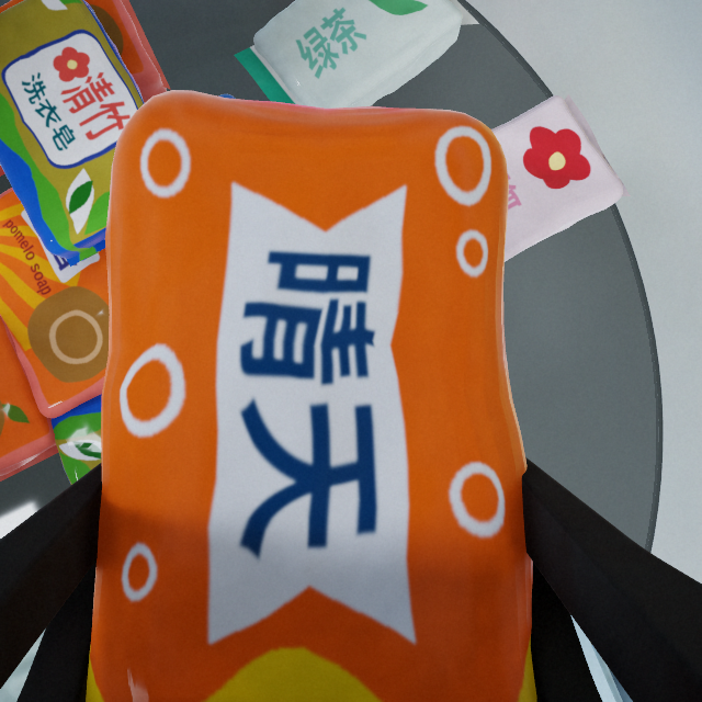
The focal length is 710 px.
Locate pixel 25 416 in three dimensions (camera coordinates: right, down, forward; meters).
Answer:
(-0.150, 0.030, 0.329)

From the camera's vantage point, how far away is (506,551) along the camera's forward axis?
9.5 cm

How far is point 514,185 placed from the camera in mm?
355

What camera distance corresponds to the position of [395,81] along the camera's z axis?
14.61 inches

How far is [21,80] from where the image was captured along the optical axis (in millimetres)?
308

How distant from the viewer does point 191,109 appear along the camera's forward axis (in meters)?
0.10

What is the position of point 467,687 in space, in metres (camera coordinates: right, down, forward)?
(0.015, 0.043, 0.091)

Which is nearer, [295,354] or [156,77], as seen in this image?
[295,354]

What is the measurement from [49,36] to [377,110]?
0.873 ft

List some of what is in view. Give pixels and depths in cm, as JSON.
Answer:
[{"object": "large orange yellow soap pack", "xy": [314, 551], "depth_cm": 9.4}]

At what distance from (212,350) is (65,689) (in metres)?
0.05

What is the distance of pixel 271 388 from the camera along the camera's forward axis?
0.10 m

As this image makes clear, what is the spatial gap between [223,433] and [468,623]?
4.1cm

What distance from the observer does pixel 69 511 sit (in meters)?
0.09

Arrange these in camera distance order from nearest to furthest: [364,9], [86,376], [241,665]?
[241,665], [86,376], [364,9]

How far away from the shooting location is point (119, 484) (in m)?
0.10

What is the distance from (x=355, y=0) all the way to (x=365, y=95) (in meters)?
0.05

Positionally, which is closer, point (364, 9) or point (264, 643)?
point (264, 643)
